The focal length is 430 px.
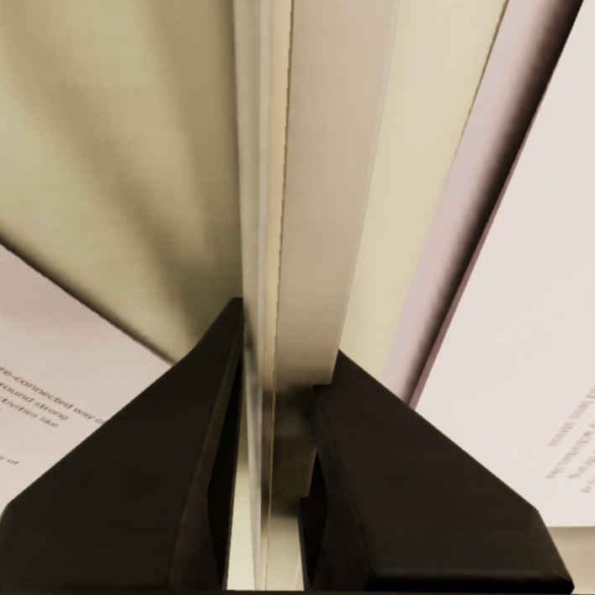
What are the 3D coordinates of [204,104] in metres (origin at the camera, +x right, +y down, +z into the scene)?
(-0.025, -0.050, 0.107)

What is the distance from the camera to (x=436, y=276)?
113mm

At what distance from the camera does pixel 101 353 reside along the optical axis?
150 mm

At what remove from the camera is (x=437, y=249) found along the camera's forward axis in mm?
108

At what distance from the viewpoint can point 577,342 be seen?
0.390 feet

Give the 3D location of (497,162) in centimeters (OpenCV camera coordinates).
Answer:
(4.1, -2.8, 9.3)

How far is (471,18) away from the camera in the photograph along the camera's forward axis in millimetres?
78

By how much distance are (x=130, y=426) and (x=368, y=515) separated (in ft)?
0.10

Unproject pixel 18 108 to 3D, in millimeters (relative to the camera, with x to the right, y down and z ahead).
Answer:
(-73, -49, 102)

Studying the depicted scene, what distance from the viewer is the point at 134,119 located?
0.11 meters

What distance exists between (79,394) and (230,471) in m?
0.10

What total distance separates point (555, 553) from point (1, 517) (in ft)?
0.18

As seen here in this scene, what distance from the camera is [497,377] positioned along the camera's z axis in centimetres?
12.7

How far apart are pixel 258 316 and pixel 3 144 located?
9.6 cm

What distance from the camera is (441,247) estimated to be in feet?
0.35

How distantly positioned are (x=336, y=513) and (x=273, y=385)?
22 mm

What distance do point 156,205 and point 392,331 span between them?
0.08 meters

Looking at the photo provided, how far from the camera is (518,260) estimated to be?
0.10 meters
